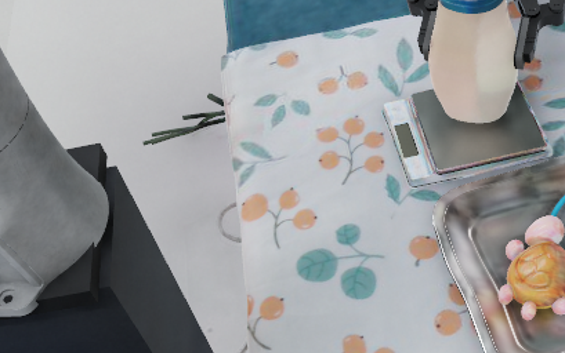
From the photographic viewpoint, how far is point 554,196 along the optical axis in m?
0.699

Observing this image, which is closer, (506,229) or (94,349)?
(506,229)

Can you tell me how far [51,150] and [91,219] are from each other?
7.8 cm

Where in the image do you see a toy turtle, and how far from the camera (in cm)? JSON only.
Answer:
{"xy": [550, 272], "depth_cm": 62.1}

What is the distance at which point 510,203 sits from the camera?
70.0cm

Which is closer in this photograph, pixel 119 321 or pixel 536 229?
pixel 536 229

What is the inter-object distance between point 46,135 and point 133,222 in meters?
0.179

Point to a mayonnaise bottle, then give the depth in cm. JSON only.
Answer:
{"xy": [484, 83], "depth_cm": 67.9}

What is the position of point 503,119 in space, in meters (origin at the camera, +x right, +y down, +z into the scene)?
(0.196, -0.051, 0.745)

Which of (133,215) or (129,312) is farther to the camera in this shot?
(133,215)

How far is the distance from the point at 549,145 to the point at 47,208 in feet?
1.401

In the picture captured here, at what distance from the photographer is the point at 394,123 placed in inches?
30.51

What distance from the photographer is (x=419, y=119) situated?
764 millimetres

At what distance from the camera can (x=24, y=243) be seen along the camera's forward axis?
0.685 m

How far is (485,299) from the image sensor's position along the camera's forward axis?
0.639m

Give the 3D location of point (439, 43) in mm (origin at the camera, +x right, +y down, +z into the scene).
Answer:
(125, -106, 668)

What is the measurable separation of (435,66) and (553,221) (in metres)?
0.155

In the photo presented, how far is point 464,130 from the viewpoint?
2.445 feet

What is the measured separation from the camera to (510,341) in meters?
0.622
